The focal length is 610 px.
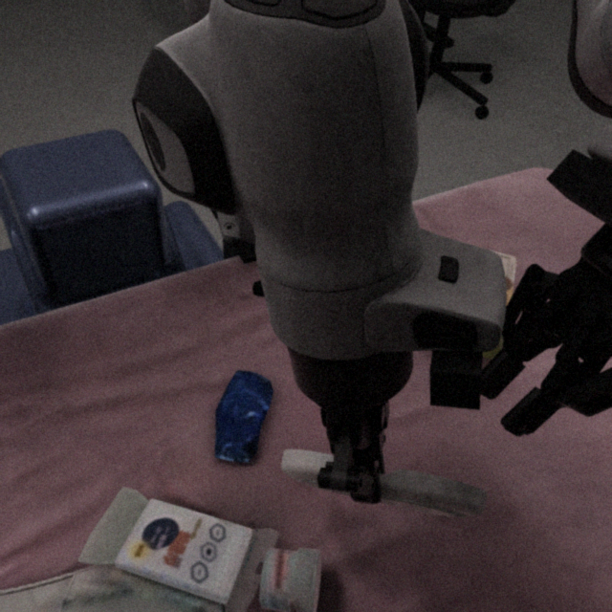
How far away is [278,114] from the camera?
0.24 meters

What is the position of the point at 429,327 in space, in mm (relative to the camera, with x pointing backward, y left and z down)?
(-304, -62, 11)

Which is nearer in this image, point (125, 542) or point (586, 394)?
point (586, 394)

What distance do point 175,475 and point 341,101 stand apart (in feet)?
1.56

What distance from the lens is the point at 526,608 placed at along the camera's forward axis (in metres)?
0.55

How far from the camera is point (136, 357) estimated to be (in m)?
0.72

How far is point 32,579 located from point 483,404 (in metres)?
0.49

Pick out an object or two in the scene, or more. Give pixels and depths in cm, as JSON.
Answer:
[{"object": "blue packet", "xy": [239, 401], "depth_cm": 66.1}, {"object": "oval shell", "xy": [439, 488], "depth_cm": 43.9}, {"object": "white box", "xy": [151, 550], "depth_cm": 54.3}, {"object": "white bottle", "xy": [280, 595], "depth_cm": 50.2}]

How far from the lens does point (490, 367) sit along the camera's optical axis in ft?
1.54

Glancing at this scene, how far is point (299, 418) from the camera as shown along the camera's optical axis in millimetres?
674

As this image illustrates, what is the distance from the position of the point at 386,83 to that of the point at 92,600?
1.604ft

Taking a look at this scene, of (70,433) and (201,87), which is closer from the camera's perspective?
(201,87)

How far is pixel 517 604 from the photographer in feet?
1.80

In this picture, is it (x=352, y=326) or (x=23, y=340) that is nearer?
(x=352, y=326)

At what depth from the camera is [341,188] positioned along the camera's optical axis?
0.26 meters

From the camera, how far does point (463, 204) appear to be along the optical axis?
3.214 ft

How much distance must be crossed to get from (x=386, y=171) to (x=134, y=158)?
2.573 feet

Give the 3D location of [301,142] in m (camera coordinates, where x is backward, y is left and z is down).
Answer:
(-0.246, 0.002, -0.066)
